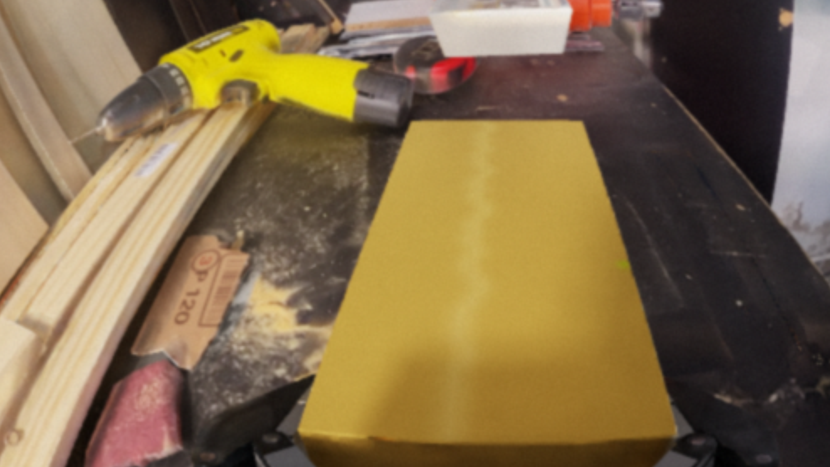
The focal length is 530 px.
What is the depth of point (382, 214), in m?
0.179
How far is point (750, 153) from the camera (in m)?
0.802
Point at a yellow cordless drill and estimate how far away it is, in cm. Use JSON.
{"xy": [224, 78], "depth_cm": 34.9}
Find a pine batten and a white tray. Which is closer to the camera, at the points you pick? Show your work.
Pine batten: pixel (63, 288), depth ≈ 19.2 cm
White tray: pixel (452, 29), depth ≈ 28.1 cm
Comparison: 19.2 < 28.1
Closer to the camera: pine batten
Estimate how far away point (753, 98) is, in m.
0.766
